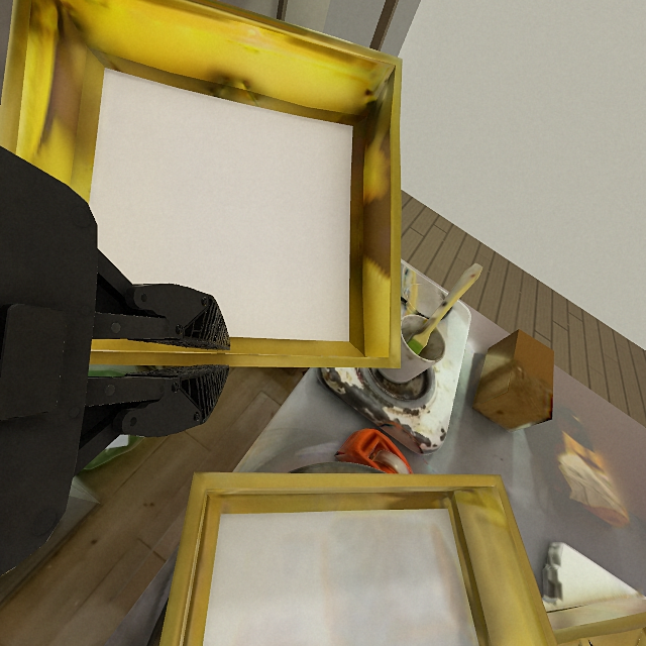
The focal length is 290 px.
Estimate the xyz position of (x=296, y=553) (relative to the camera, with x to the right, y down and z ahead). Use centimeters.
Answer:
(-2.1, 18.4, 23.4)

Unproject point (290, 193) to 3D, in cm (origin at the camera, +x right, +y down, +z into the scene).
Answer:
(-3.1, -12.1, 27.5)

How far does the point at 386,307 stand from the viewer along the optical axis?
0.231m

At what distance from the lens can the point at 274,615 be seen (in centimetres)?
21.0

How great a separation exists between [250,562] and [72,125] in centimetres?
36.0

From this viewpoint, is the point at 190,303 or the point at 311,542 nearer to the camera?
the point at 190,303

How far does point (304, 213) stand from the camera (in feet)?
0.906

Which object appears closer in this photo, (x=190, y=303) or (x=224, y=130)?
(x=190, y=303)

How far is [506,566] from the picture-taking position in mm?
241

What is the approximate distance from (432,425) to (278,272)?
0.337 meters

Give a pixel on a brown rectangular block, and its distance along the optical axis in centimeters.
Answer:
(502, 390), 48.3 centimeters

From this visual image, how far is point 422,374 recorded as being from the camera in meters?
0.489

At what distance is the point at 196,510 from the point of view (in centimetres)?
18.1

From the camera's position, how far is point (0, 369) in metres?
0.052

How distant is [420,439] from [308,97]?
1.438ft

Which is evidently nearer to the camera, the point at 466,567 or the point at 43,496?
the point at 43,496

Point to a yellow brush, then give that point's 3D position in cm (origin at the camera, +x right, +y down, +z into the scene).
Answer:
(417, 338), at (14.4, 2.4, 44.7)

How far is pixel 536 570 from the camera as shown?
1.333 ft
